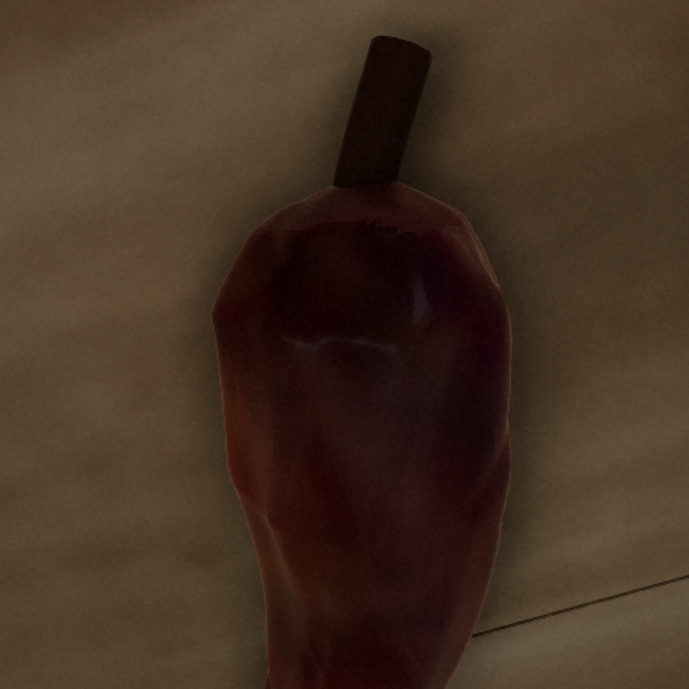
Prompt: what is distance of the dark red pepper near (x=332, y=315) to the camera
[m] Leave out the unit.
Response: 0.113

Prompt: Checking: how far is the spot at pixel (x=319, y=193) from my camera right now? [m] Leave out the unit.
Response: 0.122

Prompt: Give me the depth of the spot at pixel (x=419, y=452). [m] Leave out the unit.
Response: 0.116

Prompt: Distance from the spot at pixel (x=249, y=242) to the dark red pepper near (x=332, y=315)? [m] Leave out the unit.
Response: 0.021

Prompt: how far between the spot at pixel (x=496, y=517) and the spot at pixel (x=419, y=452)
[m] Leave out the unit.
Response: 0.024

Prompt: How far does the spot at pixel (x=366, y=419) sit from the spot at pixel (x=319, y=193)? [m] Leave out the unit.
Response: 0.035

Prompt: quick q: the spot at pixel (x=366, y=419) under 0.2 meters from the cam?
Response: Yep

